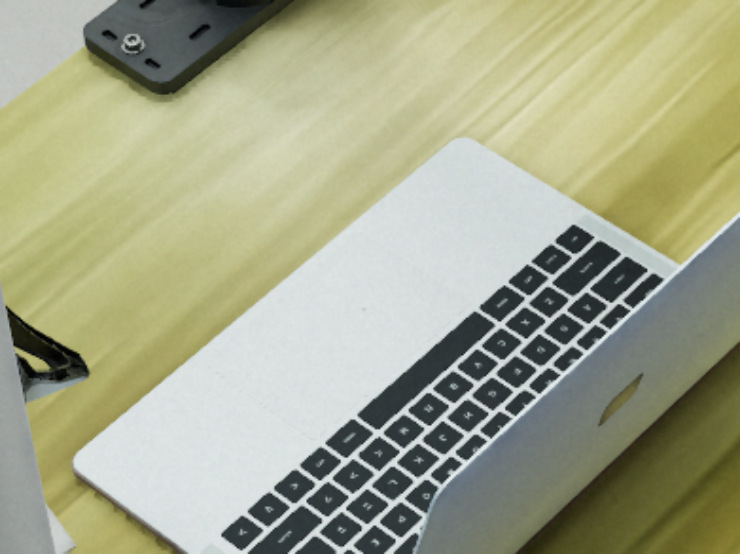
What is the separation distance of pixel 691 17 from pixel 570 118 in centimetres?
10.6

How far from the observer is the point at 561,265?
1.583 metres

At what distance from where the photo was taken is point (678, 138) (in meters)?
1.654

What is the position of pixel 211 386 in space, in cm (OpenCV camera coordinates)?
(-8.2, 5.7, 154.3)

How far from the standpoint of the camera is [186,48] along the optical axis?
1693mm

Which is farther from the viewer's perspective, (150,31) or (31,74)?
(31,74)

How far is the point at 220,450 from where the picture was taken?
1.514 m

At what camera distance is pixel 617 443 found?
1472mm

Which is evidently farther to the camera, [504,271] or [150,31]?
[150,31]

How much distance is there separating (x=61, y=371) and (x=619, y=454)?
0.979ft

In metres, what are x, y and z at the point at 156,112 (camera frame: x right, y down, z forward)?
(-0.120, -0.093, 1.683)

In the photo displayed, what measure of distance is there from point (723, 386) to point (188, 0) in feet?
1.315

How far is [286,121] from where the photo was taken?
1.674 m

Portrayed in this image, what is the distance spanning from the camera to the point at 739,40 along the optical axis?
1702 millimetres

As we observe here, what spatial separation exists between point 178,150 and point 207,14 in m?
0.094

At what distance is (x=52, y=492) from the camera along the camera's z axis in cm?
151.1

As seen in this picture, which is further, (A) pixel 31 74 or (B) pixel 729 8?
(A) pixel 31 74
